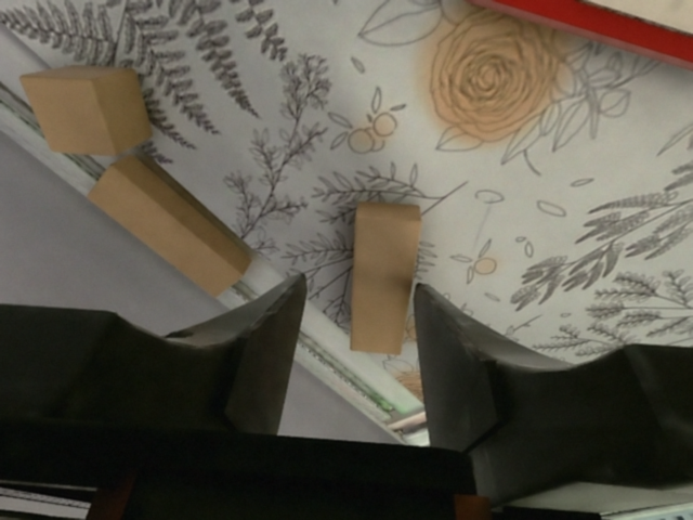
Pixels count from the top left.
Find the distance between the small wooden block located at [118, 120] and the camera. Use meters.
0.125 metres
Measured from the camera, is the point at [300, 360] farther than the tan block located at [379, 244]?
yes
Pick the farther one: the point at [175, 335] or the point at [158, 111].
the point at [158, 111]
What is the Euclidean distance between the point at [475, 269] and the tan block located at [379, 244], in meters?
0.050 metres
